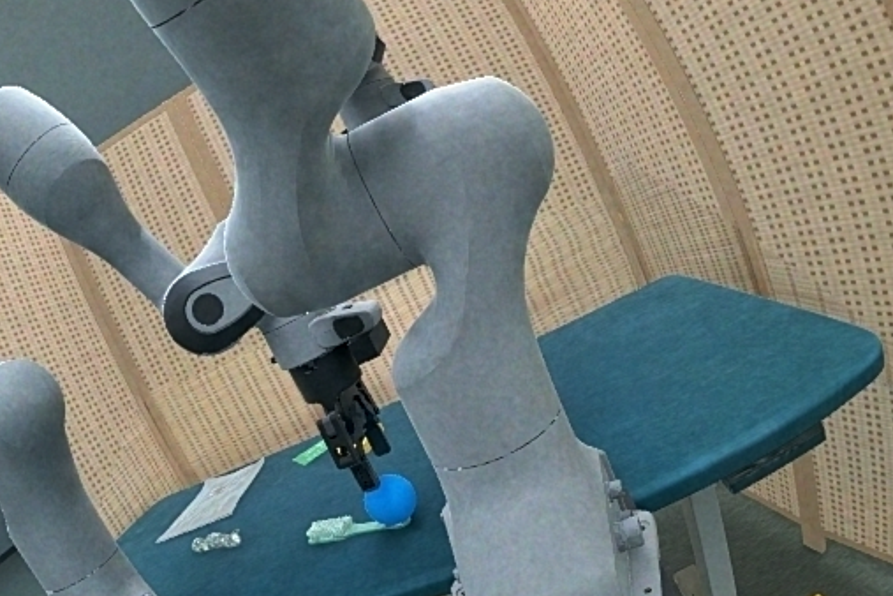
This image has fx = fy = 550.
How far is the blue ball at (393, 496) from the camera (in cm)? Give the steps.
Real size ≈ 6.1 cm
Edges: (372, 518), (408, 482)
Apparent size = √((408 − 372)² + (518 − 482)²) = 51 px
Depth = focal length × real size / apparent size = 550 × 6.1 / 51 = 65.8 cm
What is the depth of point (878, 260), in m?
0.60
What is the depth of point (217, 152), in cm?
137.9
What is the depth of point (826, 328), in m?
0.51
